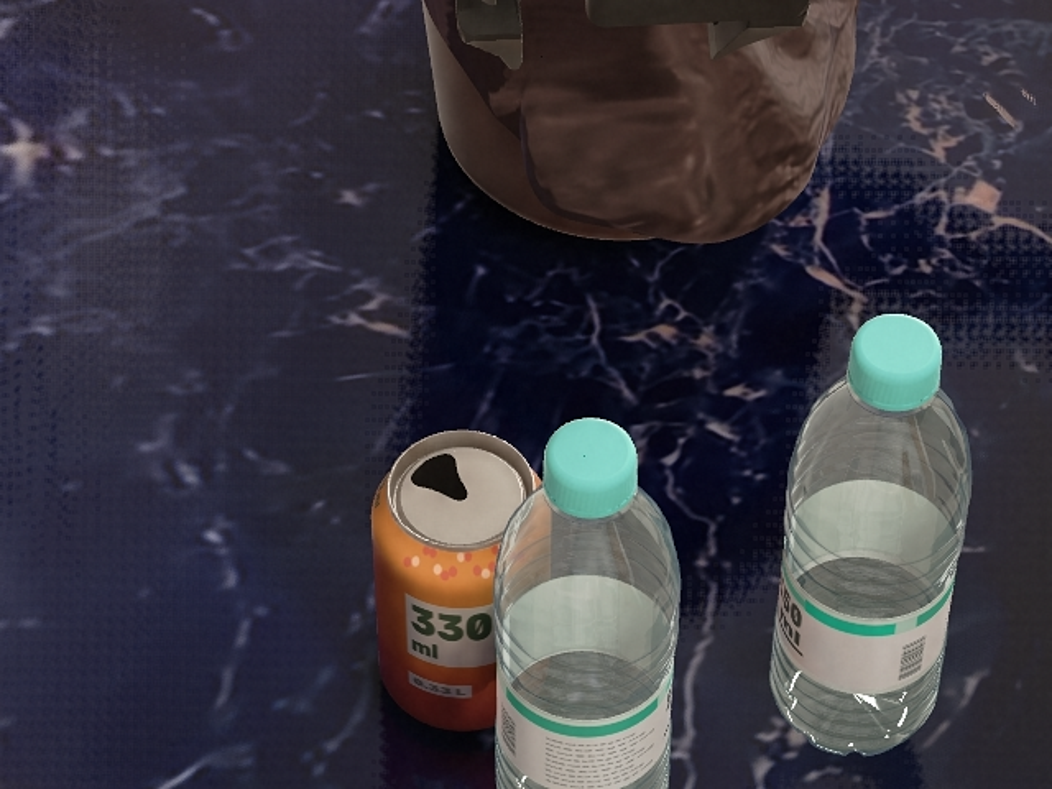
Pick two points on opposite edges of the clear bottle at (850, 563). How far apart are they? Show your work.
Physical span ≈ 6.3 cm
Endpoints: (782, 553), (954, 580)
Span in the image = sqrt((954 - 782)^2 + (580 - 553)^2) = 174 px
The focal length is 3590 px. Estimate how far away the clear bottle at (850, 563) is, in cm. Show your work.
Depth = focal length * physical span / span in the image = 3590 * 6.3 / 174 = 130.0 cm
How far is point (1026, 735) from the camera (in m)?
1.377
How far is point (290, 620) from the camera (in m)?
1.410
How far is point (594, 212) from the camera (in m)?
1.430
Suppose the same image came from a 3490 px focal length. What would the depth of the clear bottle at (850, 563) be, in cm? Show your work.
Depth = focal length * physical span / span in the image = 3490 * 6.3 / 174 = 126.4 cm
